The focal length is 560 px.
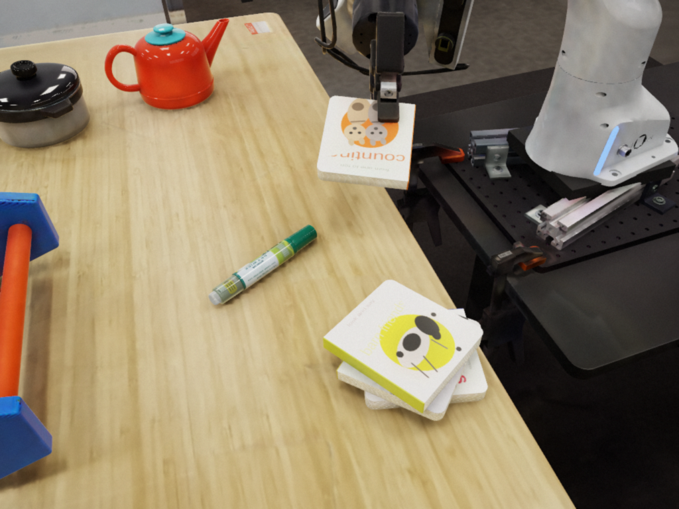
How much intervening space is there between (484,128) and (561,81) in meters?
0.29

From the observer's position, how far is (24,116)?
0.70 m

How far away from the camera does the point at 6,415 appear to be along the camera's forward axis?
357 millimetres

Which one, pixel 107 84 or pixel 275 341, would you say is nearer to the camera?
pixel 275 341

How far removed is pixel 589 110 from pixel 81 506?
73.1 centimetres

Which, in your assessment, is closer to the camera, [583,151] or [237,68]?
[583,151]

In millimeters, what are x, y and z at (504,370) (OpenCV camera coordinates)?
(451, 316, 1522)

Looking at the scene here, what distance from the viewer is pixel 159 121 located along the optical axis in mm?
788

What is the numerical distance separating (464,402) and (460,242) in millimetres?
1475

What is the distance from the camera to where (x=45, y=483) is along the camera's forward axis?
16.33 inches

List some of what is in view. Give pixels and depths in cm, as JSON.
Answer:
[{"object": "gray pot", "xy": [56, 122], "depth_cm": 73.1}, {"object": "white book", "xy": [358, 137], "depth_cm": 55.4}, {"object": "green marker", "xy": [271, 259], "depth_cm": 55.7}, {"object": "black lidded cookware", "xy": [24, 77], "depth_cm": 71.9}, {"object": "red teapot", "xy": [174, 71], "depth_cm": 77.0}]

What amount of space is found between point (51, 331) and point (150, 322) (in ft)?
0.30

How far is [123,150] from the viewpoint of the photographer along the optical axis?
0.74m

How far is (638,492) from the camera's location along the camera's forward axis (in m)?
1.28

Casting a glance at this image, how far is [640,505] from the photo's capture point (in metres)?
1.25

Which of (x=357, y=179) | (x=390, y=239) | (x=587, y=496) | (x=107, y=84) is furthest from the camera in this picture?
(x=587, y=496)

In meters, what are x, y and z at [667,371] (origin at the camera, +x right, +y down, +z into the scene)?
(0.880, 0.314, 1.499)

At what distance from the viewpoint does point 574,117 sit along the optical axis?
766 mm
